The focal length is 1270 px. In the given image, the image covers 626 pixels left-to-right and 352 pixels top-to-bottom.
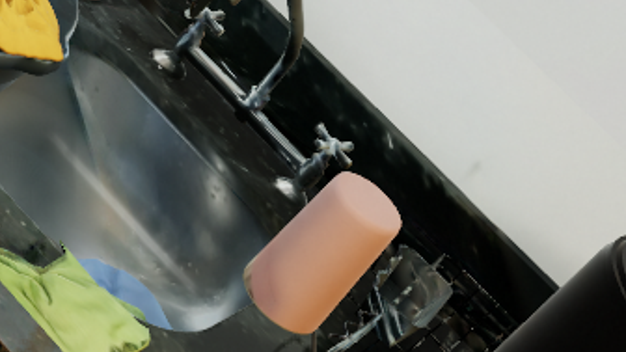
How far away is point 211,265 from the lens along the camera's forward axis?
1375 mm

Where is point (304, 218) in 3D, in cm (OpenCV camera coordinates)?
(-0.6, 3.3, 98.5)

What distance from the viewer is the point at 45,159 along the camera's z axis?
1.400 metres

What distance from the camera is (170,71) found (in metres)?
1.402

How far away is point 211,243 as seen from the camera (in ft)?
4.501

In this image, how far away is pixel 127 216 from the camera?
4.582 ft

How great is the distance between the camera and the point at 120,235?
1.383 meters

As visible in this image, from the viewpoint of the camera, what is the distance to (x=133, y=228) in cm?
139.3

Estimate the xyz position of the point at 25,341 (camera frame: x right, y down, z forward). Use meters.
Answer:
(-0.207, 0.120, 0.916)

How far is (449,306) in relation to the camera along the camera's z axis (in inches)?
54.84
